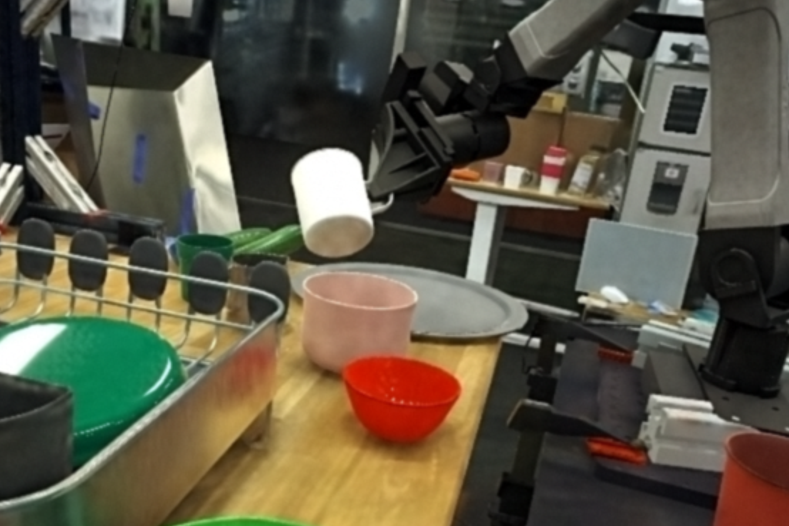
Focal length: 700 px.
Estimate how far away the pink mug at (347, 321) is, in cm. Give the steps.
Physical size ~ 11.9 cm
Opposite edges: (301, 319), (411, 326)
Size in pixels = sqrt((411 - 301)**2 + (326 - 319)**2) = 110 px
Distance = focal length * physical size / size in pixels = 700 * 11.9 / 110 = 75.7 cm
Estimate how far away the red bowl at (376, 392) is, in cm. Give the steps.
Physical size ~ 9.5 cm
Opposite edges: (350, 399), (457, 399)
Size in pixels = 457 - 350 = 107 px
Distance = focal length * physical size / size in pixels = 700 * 9.5 / 107 = 62.1 cm
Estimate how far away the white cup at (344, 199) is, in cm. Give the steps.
Physical size ~ 10.2 cm
Opposite edges: (333, 148), (356, 252)
Size in pixels = sqrt((356 - 333)**2 + (252 - 148)**2) = 107 px
Distance = focal length * physical size / size in pixels = 700 * 10.2 / 107 = 66.7 cm
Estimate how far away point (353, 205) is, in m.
0.65
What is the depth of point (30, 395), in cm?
33.3
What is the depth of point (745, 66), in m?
0.58
